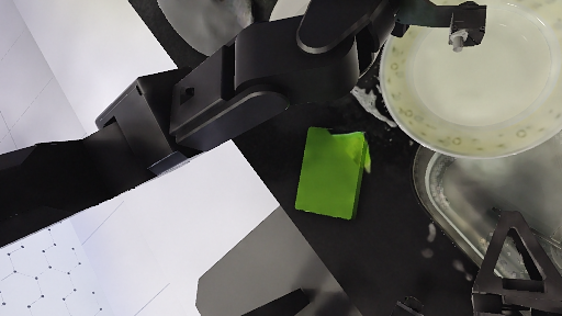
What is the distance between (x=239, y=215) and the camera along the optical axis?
1524 millimetres

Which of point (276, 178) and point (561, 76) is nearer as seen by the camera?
point (561, 76)

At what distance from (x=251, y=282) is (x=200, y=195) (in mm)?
537

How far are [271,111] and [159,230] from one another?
57.58 inches

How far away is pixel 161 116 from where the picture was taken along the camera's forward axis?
424 millimetres

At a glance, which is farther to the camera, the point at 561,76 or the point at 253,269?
the point at 253,269

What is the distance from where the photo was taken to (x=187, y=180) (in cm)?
165.2

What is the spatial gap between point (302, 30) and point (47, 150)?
1.008 feet

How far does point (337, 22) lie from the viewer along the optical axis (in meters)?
0.313

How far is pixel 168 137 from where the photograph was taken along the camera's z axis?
0.422 m

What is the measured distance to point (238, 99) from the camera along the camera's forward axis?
0.342 meters

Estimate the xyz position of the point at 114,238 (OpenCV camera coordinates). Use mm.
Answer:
(-768, 373, 1774)

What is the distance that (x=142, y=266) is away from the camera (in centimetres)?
168.8

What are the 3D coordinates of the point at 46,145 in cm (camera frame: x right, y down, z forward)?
(-25.8, -1.4, 42.3)

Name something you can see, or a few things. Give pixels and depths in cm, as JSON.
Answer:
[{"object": "green sponge", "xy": [337, 194], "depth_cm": 48.4}]

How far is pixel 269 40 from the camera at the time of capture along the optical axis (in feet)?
1.103

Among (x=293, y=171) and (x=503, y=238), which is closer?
(x=503, y=238)

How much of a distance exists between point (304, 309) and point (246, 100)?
3.043 ft
